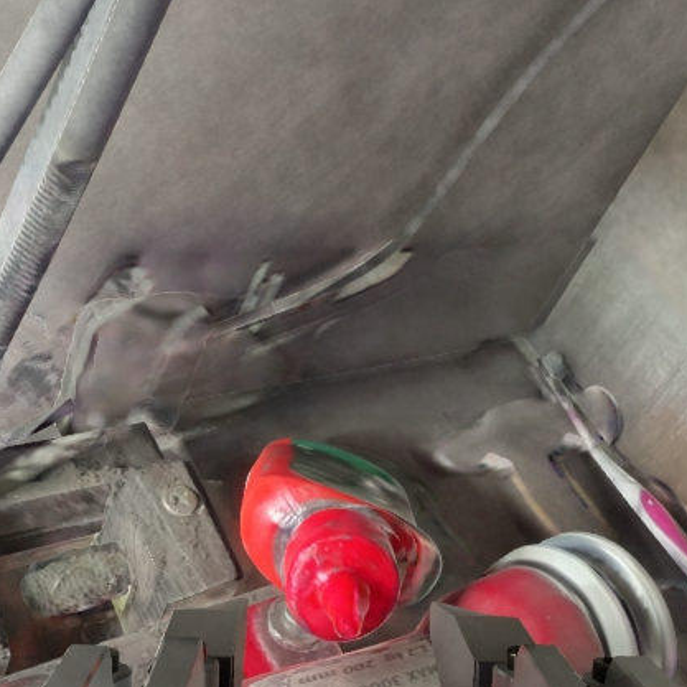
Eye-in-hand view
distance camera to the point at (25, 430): 0.32 meters
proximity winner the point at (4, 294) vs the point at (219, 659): The point at (219, 659)
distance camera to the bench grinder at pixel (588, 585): 0.27 meters
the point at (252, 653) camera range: 0.27 meters
